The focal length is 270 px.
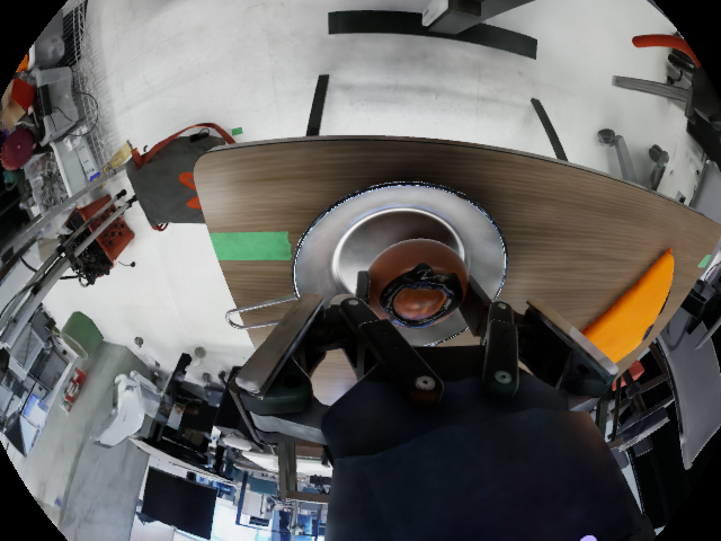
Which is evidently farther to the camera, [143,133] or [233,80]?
[143,133]

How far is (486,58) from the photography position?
1.907ft

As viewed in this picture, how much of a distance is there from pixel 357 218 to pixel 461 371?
0.107 metres

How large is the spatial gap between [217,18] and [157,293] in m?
1.352

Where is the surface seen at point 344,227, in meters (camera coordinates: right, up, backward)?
(-0.010, 0.026, -0.165)

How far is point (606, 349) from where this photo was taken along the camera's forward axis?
0.247 metres

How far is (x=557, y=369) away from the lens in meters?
0.101

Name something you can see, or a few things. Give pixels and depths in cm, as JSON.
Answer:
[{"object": "grey bag", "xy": [168, 187], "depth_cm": 69.9}, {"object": "orange brown round toy", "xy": [421, 281], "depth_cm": 14.1}, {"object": "orange folded cloth", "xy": [632, 327], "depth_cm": 21.9}]

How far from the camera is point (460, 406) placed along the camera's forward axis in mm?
71

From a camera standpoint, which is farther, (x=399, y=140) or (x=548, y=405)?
(x=399, y=140)

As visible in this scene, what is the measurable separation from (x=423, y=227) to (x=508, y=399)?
0.117 m

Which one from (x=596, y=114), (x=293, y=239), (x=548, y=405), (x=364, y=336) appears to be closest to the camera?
(x=548, y=405)

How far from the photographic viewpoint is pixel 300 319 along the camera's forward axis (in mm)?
102

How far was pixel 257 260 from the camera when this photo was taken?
7.38 inches

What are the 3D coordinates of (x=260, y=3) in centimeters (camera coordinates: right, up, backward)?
(-28.9, 77.1, -48.7)

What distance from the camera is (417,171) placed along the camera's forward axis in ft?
0.477

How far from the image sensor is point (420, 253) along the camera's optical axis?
14.0 centimetres

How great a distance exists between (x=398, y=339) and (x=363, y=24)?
0.794m
